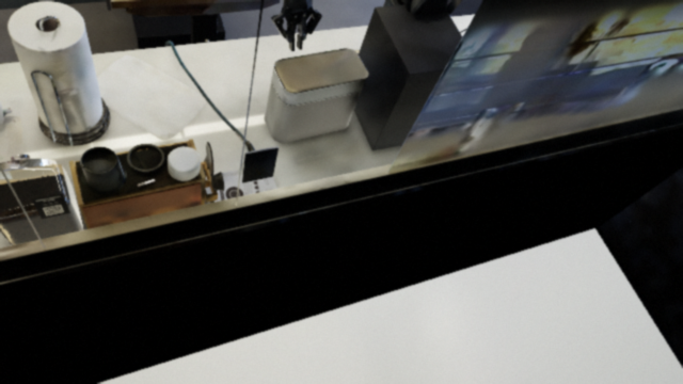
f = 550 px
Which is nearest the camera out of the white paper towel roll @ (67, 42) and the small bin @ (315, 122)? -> the white paper towel roll
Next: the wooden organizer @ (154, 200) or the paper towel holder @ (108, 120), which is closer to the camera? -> the wooden organizer
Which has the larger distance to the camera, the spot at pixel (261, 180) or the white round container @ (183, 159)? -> the spot at pixel (261, 180)
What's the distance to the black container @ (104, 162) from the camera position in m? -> ~1.08 m
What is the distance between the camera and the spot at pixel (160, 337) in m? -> ~1.71 m
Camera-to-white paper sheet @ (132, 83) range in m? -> ~1.51 m
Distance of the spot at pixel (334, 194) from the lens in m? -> ~1.41 m
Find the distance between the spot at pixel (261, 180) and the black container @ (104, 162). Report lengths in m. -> ~0.44 m
